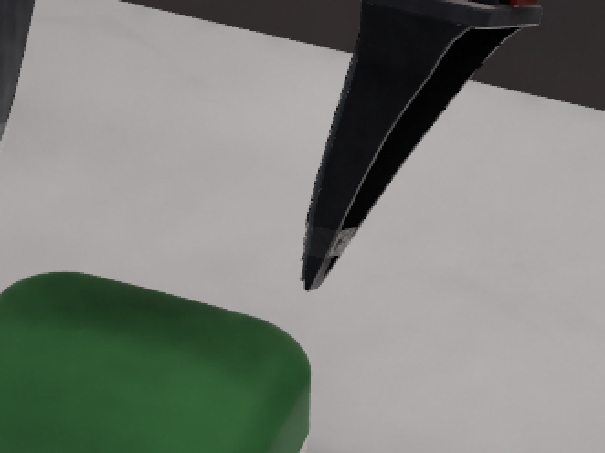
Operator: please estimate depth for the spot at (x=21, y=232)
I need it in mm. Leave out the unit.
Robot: 810
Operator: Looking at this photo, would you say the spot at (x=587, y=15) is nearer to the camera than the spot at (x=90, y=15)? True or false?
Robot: false
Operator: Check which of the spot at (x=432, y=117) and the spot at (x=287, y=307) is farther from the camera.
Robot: spot at (x=287, y=307)
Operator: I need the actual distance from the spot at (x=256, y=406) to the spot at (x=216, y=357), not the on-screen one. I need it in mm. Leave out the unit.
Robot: 18
